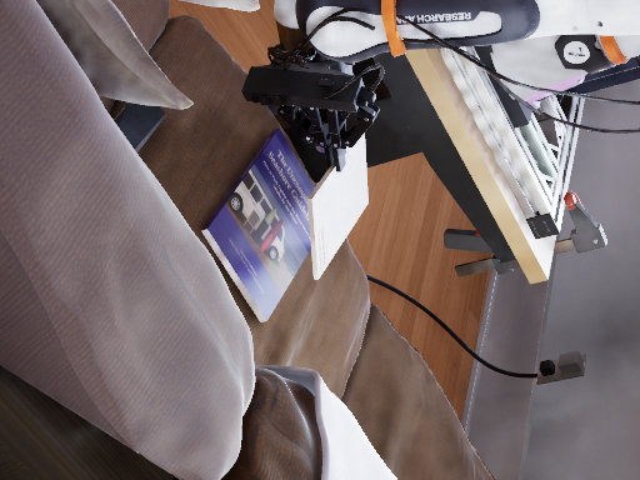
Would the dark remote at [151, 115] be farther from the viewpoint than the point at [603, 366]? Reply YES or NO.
NO
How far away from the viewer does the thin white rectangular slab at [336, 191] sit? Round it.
~169 centimeters
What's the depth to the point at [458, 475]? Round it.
~208 centimeters
